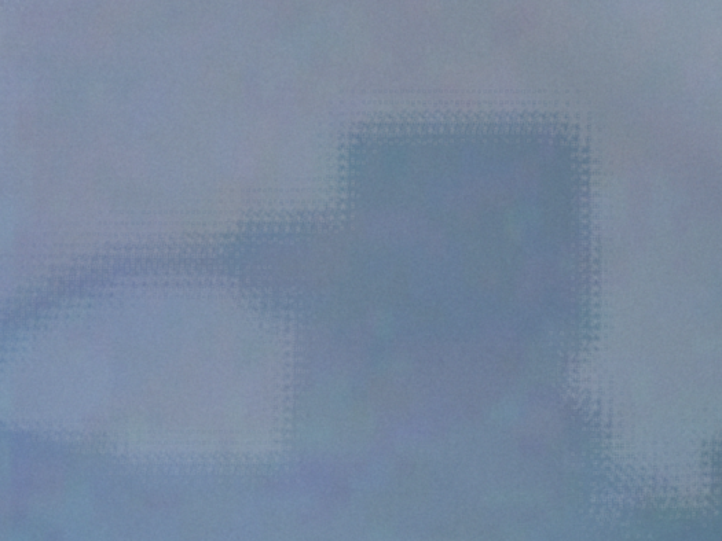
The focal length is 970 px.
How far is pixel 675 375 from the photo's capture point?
7.0 centimetres

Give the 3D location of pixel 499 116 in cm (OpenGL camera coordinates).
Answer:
(1.0, 1.1, -7.2)

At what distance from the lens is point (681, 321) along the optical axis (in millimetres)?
70

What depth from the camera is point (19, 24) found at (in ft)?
0.239

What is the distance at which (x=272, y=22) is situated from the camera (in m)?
0.073

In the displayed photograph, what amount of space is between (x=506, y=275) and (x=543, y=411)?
0.033ft

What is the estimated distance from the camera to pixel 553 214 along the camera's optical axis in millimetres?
71

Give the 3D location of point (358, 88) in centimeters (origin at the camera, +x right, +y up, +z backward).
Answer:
(0.0, 1.3, -7.2)

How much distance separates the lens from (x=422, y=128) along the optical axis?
72 mm

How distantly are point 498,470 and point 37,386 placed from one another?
0.111 feet

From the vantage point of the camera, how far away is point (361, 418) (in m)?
0.070

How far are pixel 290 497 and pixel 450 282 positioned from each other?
19 millimetres

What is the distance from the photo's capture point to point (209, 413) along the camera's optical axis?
7.0 cm

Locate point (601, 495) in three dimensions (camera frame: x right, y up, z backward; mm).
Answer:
(17, -16, -69)

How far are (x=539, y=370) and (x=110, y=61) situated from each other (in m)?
0.039

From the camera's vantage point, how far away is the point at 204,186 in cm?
7.2
